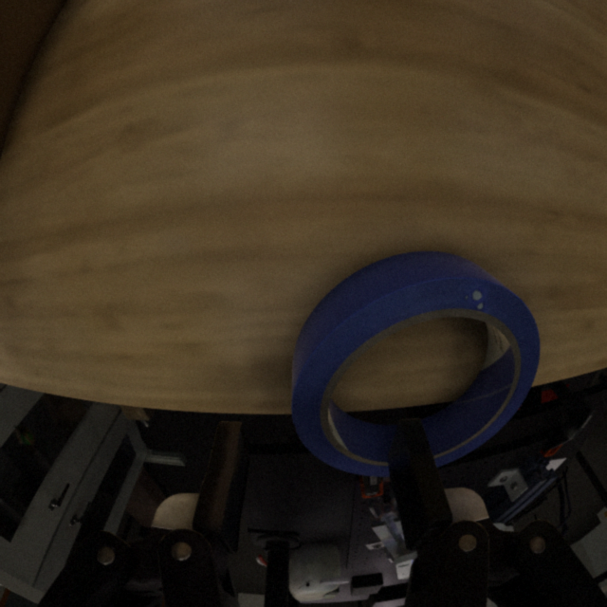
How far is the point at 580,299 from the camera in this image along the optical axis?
0.11 m

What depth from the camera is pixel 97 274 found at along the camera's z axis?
105 mm

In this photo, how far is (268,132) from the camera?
0.276ft

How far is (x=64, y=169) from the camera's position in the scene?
0.09 metres

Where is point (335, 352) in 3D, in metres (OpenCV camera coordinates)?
(0.010, 0.015, 0.091)

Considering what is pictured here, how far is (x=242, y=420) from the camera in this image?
1.29m

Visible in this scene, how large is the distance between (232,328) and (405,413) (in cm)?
135.3

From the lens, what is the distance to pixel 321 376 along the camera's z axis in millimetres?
95

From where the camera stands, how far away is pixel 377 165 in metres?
0.09

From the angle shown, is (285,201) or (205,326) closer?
(285,201)

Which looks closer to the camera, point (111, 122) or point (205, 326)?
point (111, 122)

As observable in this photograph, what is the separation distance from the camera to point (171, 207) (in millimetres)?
94

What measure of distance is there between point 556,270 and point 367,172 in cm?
9.8

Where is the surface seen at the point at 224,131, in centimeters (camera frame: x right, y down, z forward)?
(-2.5, -5.5, 8.3)

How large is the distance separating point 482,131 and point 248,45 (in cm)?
8.3

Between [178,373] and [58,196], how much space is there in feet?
0.31

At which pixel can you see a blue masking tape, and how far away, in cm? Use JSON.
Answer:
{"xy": [439, 292], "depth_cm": 8.2}

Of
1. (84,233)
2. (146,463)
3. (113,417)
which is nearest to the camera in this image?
(84,233)
